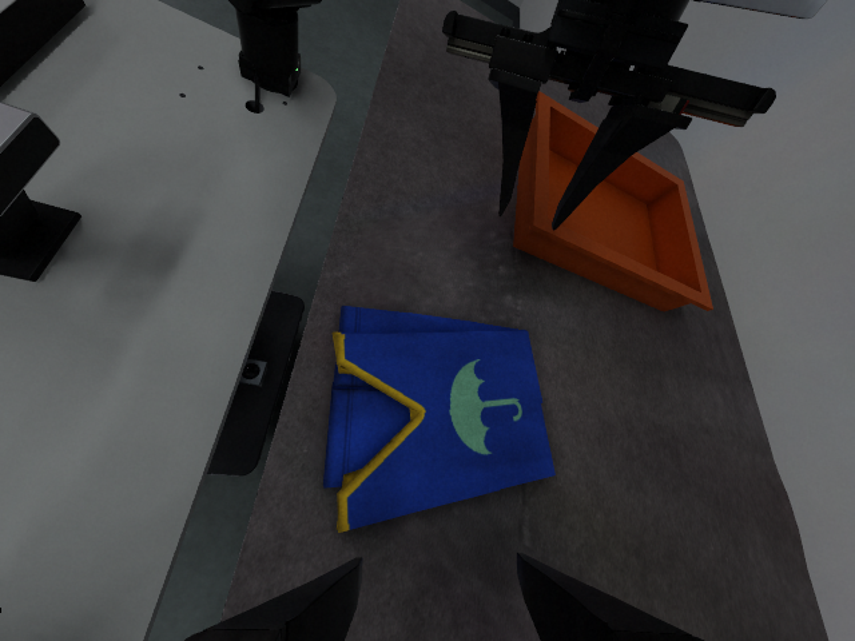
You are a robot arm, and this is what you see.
**Question:** Lateral shift needed to align the end effector with the shirt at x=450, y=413, in centimetres? Answer in JSON. Use signs: + is right.
**Answer:** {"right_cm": 1.9}

**Question:** the 3d offset from hand to the spot at x=333, y=433 in hand frame
Answer in centimetres. Answer in JSON. Positive means right and up and forward.
**Answer:** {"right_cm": -8.8, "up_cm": 3.4, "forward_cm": 11.1}

**Question:** What lateral offset do the fingertips have to make up to be aligned with the spot at x=508, y=537, in centimetres? Answer in JSON. Count right as positive.
**Answer:** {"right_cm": 7.7}

